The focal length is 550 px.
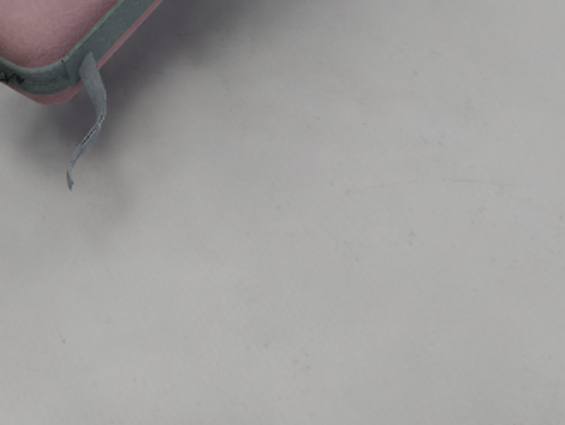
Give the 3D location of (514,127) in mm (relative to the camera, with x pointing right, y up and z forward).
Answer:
(144, 52, 384)

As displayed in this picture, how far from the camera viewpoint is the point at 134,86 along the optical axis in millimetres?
368

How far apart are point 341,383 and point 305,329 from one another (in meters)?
0.03

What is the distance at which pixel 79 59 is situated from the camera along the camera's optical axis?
10.62 inches

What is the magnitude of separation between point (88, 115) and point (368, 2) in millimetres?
216

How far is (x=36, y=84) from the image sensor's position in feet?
0.87

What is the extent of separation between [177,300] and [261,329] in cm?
4.9

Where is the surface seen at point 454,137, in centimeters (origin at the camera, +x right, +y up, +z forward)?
(10.5, 4.5, 37.5)

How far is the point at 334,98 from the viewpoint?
0.38 m

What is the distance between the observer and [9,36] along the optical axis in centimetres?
24.7

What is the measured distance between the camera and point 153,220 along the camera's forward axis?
1.059 ft

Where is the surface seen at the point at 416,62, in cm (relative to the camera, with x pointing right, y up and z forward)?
(8.7, 9.9, 40.2)

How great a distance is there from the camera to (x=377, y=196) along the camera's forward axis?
34.8 centimetres

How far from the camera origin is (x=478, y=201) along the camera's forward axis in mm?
354

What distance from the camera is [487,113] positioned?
1.271 ft
